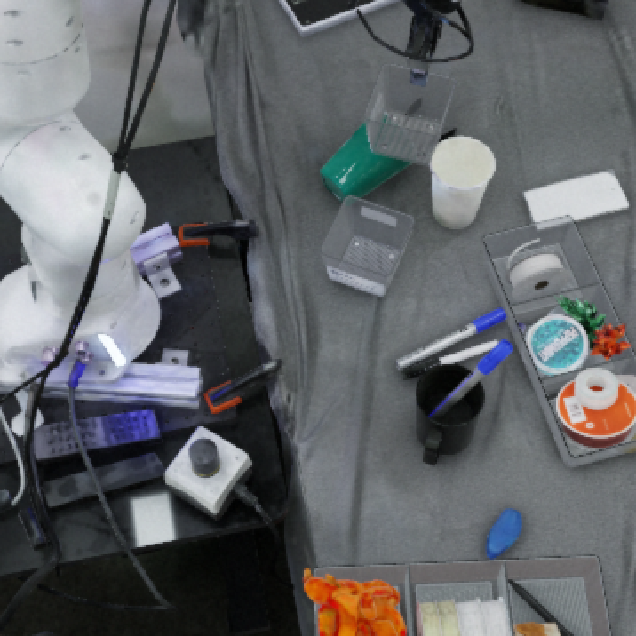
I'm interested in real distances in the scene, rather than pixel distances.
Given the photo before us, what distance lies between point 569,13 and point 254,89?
51.8cm

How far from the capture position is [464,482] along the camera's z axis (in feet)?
4.559

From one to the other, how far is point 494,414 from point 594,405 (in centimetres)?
13.0

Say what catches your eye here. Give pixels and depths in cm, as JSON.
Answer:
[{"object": "clear container", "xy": [436, 102], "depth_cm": 147.5}]

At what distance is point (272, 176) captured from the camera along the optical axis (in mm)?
1608

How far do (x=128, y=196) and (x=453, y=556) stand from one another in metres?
0.593

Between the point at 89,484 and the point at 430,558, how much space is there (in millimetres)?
426

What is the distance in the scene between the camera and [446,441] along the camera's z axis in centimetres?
135.3

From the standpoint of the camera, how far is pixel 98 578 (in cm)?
208.2

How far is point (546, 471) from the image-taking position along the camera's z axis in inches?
54.84

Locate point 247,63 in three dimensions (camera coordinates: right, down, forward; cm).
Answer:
(-10.7, -39.1, 171.0)

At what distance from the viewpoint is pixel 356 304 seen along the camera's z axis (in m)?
1.510

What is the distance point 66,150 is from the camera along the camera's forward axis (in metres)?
1.093

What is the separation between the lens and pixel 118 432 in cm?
139.2

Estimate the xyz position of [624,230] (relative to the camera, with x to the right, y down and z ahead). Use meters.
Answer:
(0.432, -0.124, 1.563)
